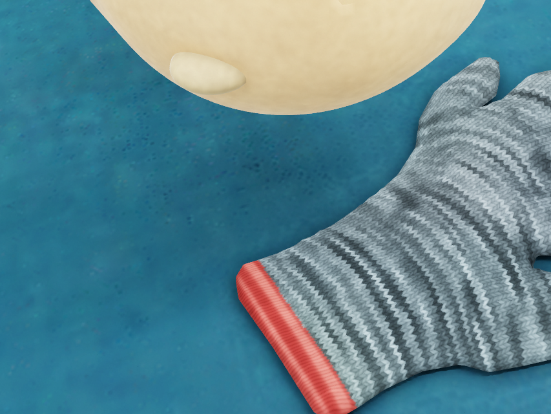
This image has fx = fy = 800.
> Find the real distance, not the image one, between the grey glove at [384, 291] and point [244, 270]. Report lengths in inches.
My estimate is 2.0 inches.
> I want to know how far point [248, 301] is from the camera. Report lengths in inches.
10.7 inches or so.
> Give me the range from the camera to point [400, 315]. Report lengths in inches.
That's 10.1 inches.
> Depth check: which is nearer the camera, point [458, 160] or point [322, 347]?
Point [322, 347] is closest.
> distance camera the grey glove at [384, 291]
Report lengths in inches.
Its depth is about 10.3 inches.
